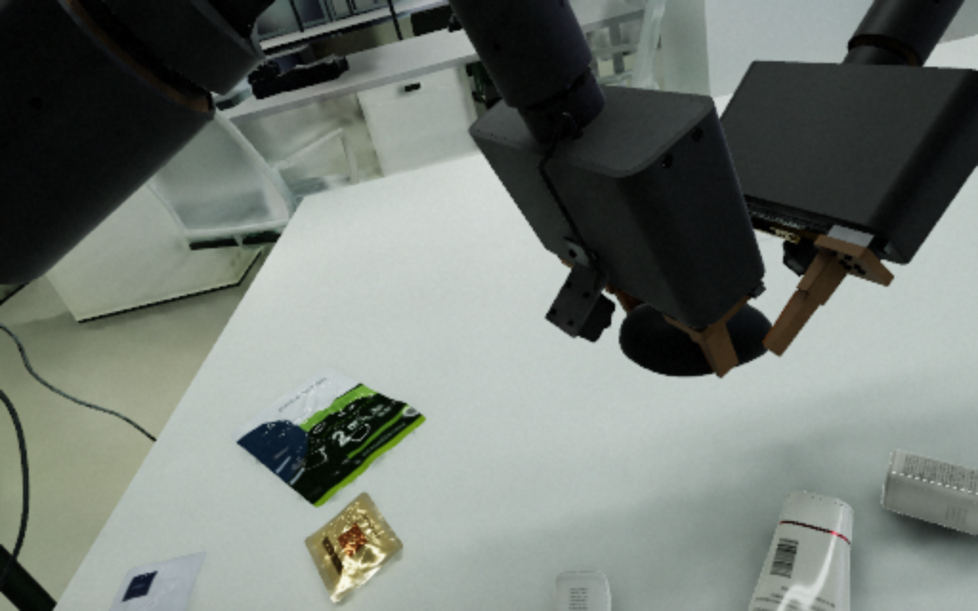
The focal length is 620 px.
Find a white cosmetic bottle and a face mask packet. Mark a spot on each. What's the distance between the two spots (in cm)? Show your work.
White cosmetic bottle: at (921, 485), depth ≈ 34.6 cm
Face mask packet: at (310, 455), depth ≈ 52.8 cm
Difference in the image plane ≈ 39.4 cm
Depth difference = 52.8 - 34.6 = 18.2 cm
Distance = √(difference in the image plane² + depth difference²) = √(39.4² + 18.2²) = 43.4 cm
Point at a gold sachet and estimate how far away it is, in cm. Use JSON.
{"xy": [348, 556], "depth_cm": 42.7}
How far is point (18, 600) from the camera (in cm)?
76.9
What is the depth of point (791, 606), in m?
0.31
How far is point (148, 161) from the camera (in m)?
0.19
